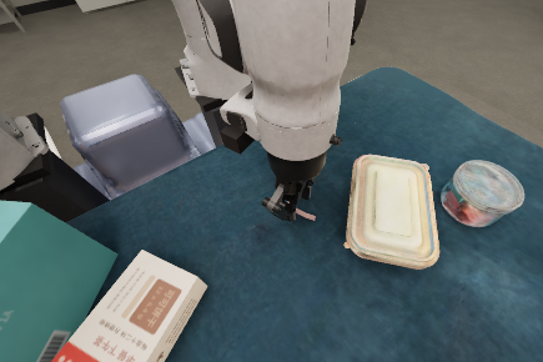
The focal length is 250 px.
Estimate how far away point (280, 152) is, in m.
0.254
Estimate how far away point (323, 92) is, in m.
0.206
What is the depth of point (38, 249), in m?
0.278
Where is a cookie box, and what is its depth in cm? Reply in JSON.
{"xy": [134, 358], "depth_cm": 28.1}
